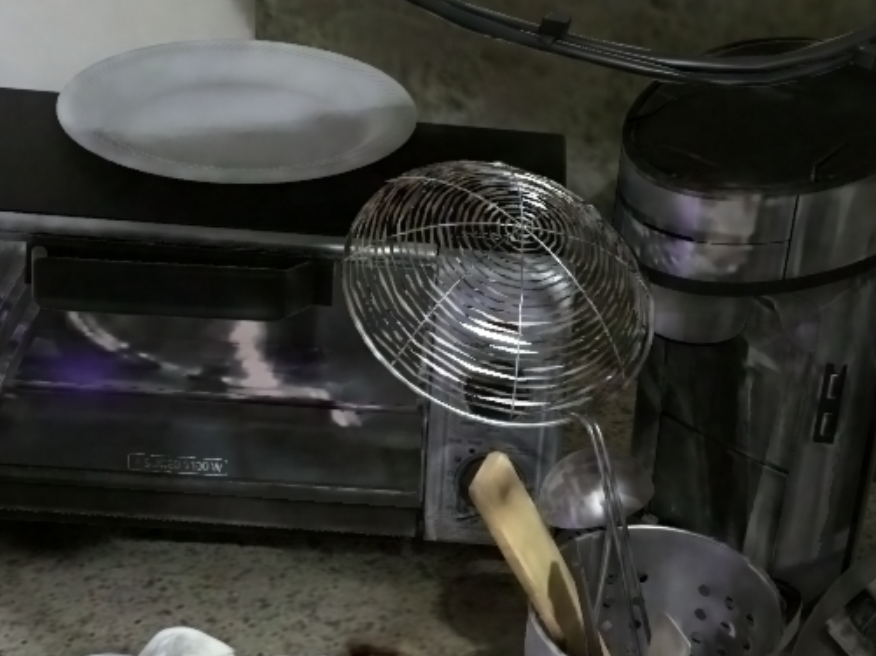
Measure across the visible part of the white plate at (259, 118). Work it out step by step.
True size ≈ 21.9 cm
Edges: (56, 111), (416, 111)
Size in pixels = 416 - 56 = 360 px
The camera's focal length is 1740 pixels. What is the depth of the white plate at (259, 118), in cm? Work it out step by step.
Depth = focal length * true size / size in pixels = 1740 * 21.9 / 360 = 105.8 cm
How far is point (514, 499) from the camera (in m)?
0.737
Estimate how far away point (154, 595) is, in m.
1.037
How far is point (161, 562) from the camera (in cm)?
106.4
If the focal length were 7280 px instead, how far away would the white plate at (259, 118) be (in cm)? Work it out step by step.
Depth = focal length * true size / size in pixels = 7280 * 21.9 / 360 = 442.9 cm
